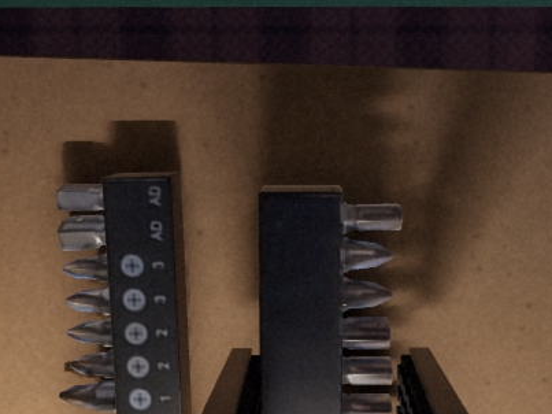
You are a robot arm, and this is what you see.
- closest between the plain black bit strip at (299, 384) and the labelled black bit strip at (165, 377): The plain black bit strip
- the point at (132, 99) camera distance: 0.13 m
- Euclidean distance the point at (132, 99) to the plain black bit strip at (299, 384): 0.08 m
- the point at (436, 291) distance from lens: 0.13 m
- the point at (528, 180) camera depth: 0.13 m
